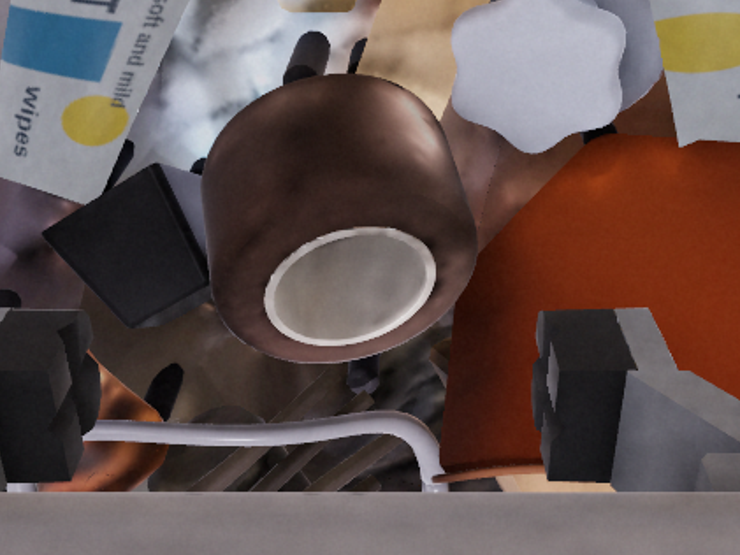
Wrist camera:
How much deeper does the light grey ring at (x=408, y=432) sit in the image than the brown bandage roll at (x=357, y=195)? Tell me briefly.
Just about 4.3 centimeters.
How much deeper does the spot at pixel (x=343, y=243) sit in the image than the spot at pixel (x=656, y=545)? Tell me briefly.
Just about 11.1 centimeters.
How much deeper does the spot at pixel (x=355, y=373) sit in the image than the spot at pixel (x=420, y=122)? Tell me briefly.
Just about 3.7 centimeters.
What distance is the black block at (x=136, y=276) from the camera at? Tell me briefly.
18.8 centimeters or so.
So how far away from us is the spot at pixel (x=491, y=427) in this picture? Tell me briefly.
Around 17.9 centimeters.
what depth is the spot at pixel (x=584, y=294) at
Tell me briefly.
Roughly 18.0 centimeters from the viewpoint.
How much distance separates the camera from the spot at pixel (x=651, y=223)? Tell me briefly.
18.0 centimeters.
